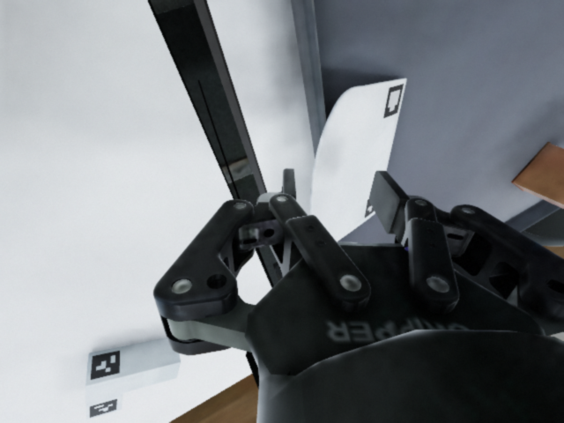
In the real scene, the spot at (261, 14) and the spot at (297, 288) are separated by 13.3 centimeters, point to point.
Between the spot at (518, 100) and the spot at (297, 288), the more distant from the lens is the spot at (518, 100).
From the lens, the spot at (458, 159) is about 27.8 centimeters away.
